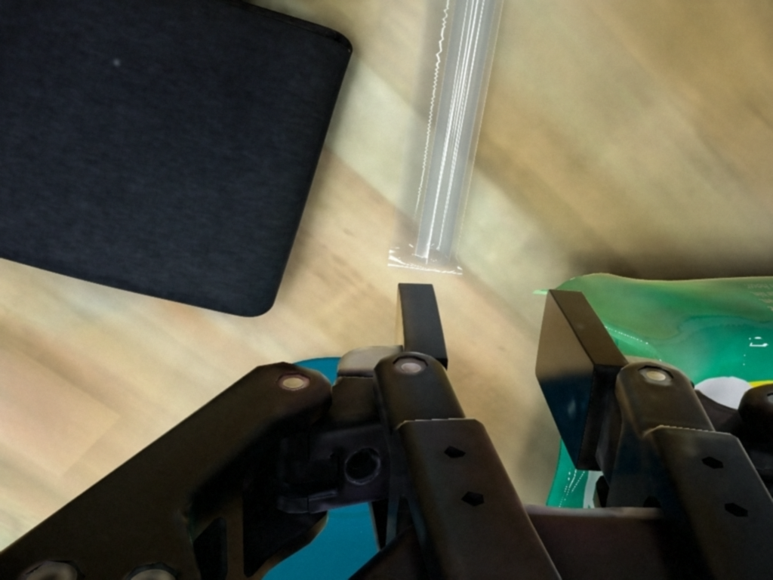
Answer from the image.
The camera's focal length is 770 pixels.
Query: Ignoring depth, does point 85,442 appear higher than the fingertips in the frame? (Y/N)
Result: N.
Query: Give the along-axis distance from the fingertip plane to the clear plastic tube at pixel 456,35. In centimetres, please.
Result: Around 6.5 centimetres.
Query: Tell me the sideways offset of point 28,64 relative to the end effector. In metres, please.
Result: Left by 0.117 metres.
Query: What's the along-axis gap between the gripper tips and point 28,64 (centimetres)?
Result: Around 6.5 centimetres.
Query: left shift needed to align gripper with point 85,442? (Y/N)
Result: Y.
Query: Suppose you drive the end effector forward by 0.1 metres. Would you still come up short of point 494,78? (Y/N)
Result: N.
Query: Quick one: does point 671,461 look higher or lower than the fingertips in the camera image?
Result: Lower.
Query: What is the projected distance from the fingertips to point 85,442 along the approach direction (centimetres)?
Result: Around 10.2 centimetres.
